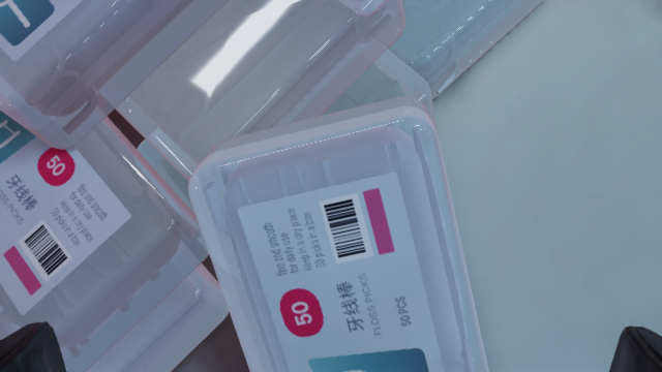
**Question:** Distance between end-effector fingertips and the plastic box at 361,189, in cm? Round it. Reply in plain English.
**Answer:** My estimate: 5 centimetres.

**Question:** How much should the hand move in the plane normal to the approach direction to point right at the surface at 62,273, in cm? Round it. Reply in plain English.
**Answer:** The in-plane displacement from the gripper axis to the surface at 62,273 amounts to 7 centimetres to the left and 3 centimetres down.

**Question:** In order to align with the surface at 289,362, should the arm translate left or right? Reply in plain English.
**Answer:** I'm going with left.

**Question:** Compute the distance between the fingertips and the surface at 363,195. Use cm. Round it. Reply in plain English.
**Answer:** Close to 5 centimetres.

